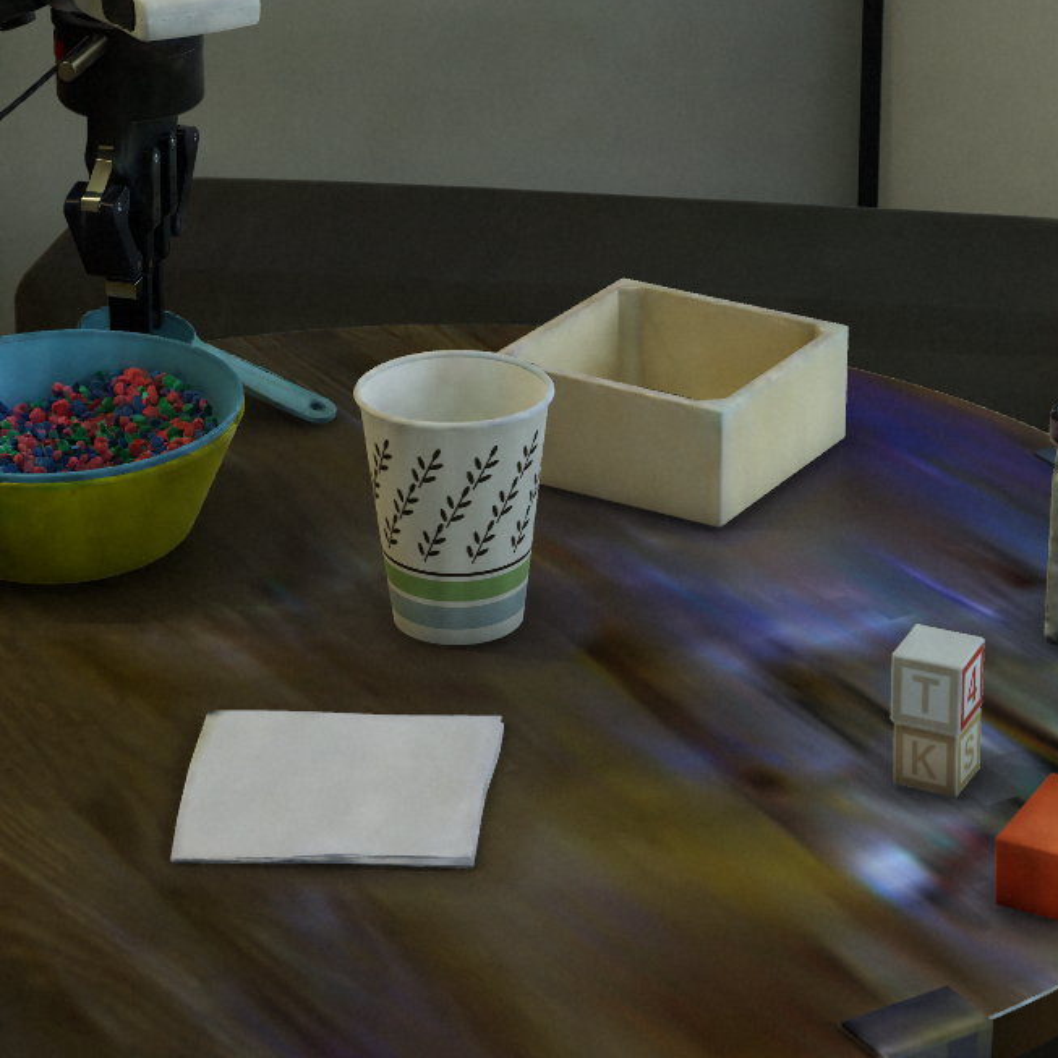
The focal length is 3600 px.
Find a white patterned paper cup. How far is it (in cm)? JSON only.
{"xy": [464, 430], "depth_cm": 155.9}
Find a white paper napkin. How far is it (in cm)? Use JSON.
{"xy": [268, 768], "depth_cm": 150.1}
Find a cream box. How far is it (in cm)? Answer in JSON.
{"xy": [739, 384], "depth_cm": 184.4}
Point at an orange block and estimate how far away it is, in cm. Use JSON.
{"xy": [1031, 857], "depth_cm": 139.3}
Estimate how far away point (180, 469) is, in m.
1.641
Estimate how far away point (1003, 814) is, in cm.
147.6
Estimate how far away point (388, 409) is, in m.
1.626
